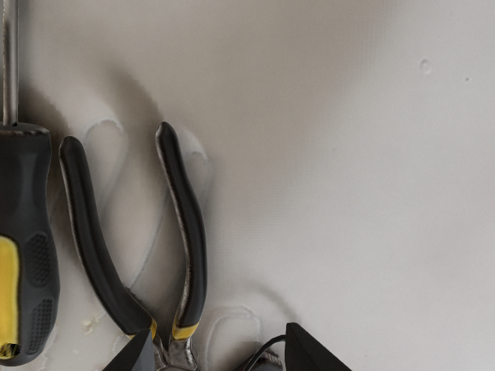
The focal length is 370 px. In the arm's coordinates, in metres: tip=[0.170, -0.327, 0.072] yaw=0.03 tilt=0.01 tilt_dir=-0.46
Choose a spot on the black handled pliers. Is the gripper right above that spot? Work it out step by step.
Black handled pliers: pixel (107, 285)
Going straight down, the gripper lands at: (213, 247)
Error right in the picture ≈ -0.043 m
Error up in the picture ≈ -0.008 m
Picture right, in the arm's axes = (cos(yaw), sin(yaw)) = (cos(0.03), sin(0.03)) = (1.000, 0.030)
Picture up, in the arm's axes = (-sin(yaw), cos(yaw)) = (-0.030, 1.000)
Move = error right * picture right + error up * picture up = -0.043 * (1.000, 0.030) + (-0.008) * (-0.030, 1.000) = (-0.043, -0.009) m
Target = tip + move = (0.170, -0.327) + (-0.043, -0.009) = (0.127, -0.336) m
Distance to move = sqrt((-0.043)^2 + (-0.009)^2) = 0.044 m
Lined up (within 0.02 m)? 0.044 >= 0.02, so no
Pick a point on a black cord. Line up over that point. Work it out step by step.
Black cord: pixel (258, 353)
Going straight down, the gripper lands at: (213, 247)
Error right in the picture ≈ 0.018 m
Error up in the picture ≈ -0.045 m
Picture right, in the arm's axes = (cos(yaw), sin(yaw)) = (cos(0.03), sin(0.03)) = (1.000, 0.030)
Picture up, in the arm's axes = (-sin(yaw), cos(yaw)) = (-0.030, 1.000)
Move = error right * picture right + error up * picture up = 0.018 * (1.000, 0.030) + (-0.045) * (-0.030, 1.000) = (0.019, -0.044) m
Target = tip + move = (0.170, -0.327) + (0.019, -0.044) = (0.189, -0.371) m
Distance to move = sqrt(0.019^2 + (-0.044)^2) = 0.048 m
Lined up already (within 0.02 m)? 0.048 >= 0.02, so no
